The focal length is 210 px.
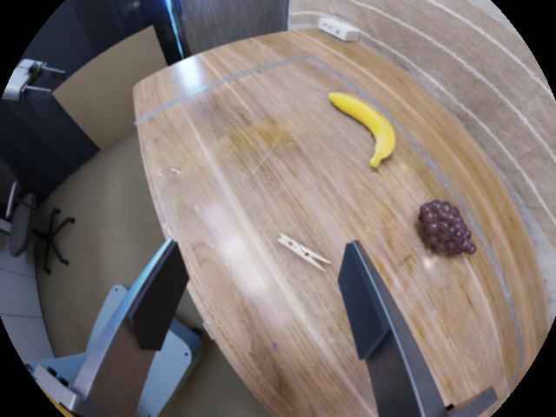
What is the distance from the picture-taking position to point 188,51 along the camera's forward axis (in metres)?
1.247

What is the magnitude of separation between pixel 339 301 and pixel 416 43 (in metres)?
0.661

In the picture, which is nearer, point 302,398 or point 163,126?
point 302,398

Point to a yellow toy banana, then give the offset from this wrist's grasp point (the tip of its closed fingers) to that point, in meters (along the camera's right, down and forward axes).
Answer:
(382,125), offset (0.188, -0.171, 0.194)

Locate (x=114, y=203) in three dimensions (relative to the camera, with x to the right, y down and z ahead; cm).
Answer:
(-124.8, -3.6, 121.8)

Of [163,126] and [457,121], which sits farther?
[457,121]

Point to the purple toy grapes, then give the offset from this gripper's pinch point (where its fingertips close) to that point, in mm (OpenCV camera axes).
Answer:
[442,232], offset (230, 2, 107)

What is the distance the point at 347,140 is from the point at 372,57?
0.413 m

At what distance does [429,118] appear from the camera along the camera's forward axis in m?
0.370

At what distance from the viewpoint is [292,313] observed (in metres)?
0.228

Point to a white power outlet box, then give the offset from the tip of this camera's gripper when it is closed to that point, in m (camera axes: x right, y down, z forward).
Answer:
(344, 29), offset (0.225, -0.611, 0.359)

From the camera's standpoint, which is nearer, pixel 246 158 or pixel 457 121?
pixel 246 158

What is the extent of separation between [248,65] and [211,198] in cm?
36.5

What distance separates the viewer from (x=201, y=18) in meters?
1.048

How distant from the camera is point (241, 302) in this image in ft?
0.762

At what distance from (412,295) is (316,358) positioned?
0.520 ft

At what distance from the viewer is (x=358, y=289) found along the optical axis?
0.261 feet

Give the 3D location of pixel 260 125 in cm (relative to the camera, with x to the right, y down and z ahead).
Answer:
(-3.1, -14.4, 33.6)

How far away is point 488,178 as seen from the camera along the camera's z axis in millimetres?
315

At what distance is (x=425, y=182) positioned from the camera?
30.1 cm

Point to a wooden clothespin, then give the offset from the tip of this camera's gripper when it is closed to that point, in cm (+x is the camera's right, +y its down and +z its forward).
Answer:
[296,247], offset (3.2, 1.8, 14.4)
